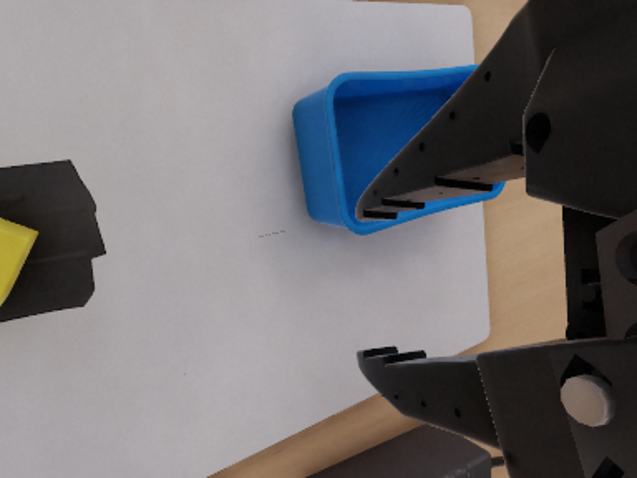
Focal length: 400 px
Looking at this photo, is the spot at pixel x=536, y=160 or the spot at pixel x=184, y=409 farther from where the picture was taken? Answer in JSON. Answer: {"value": "spot at pixel x=184, y=409"}
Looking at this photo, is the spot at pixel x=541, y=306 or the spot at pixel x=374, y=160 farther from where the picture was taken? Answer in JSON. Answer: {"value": "spot at pixel x=541, y=306"}
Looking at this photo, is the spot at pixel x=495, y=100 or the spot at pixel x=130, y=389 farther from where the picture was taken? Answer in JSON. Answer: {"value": "spot at pixel x=130, y=389"}
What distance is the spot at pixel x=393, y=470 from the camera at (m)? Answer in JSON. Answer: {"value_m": 0.213}
